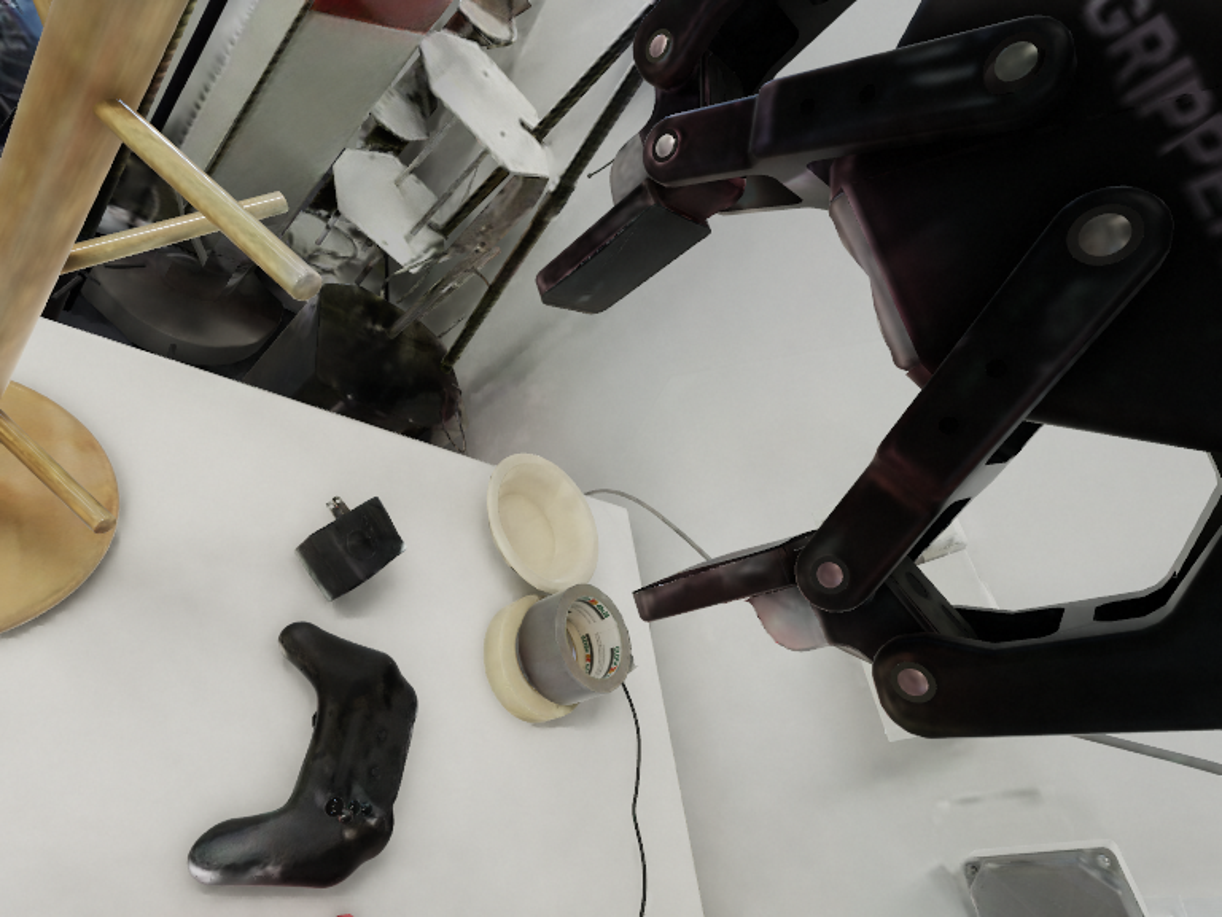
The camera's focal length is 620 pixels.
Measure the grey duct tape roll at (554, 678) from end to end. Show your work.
Actual size: about 11.1 cm
Endpoints: (523, 668), (625, 624)
Apparent size = sqrt((625 - 523)^2 + (668 - 624)^2) = 111 px
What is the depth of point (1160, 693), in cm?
7.4
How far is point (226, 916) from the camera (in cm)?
35.4
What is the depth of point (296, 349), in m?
1.010
